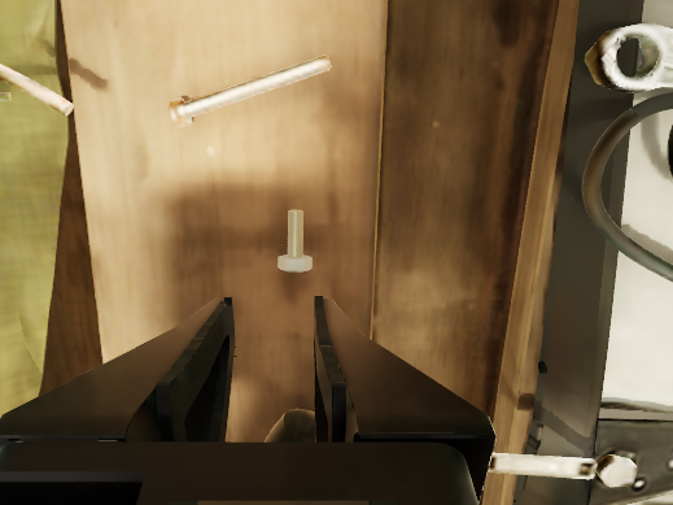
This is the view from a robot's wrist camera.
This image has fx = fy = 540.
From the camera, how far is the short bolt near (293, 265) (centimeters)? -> 17
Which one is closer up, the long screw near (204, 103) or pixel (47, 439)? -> pixel (47, 439)
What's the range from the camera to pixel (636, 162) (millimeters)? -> 162
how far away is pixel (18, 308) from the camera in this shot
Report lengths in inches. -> 7
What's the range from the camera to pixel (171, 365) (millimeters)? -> 100
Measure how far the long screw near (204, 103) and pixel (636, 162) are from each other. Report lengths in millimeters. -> 128
